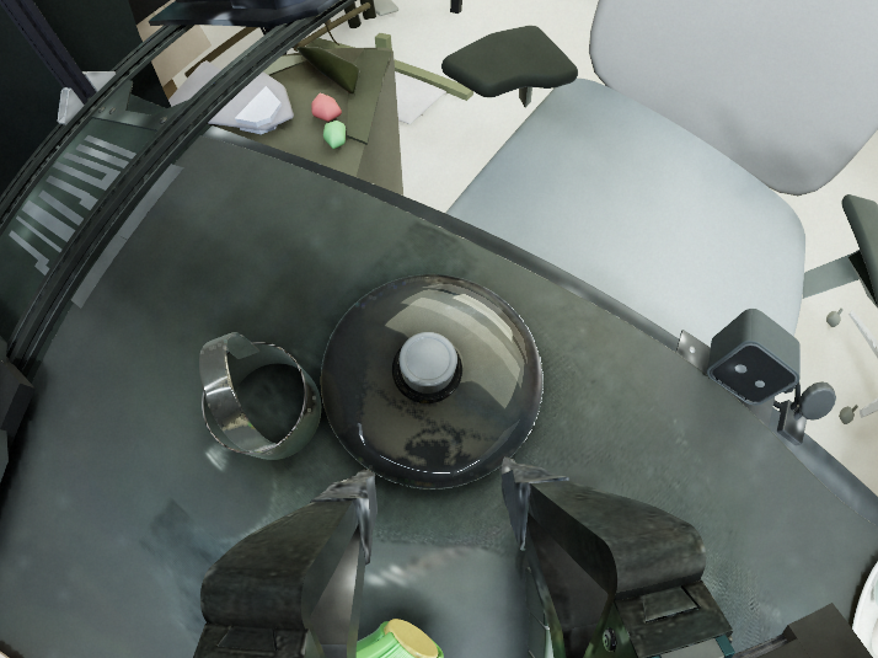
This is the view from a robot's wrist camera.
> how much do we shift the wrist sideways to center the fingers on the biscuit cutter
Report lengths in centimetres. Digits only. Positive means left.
7.7
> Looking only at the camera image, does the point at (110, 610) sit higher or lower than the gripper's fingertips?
lower
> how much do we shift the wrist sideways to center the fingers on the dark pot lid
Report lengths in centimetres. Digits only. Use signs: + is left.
0.5
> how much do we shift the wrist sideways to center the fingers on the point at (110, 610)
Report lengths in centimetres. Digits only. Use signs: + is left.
19.1
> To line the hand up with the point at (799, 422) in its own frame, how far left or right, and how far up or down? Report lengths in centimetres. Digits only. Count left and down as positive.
(-24.7, 1.7)
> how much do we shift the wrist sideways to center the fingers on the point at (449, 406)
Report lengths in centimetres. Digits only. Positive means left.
-1.1
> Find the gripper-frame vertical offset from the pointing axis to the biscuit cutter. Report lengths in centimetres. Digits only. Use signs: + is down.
-1.2
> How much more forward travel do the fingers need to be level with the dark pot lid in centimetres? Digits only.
6.7
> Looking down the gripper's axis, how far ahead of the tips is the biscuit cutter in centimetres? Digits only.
2.1
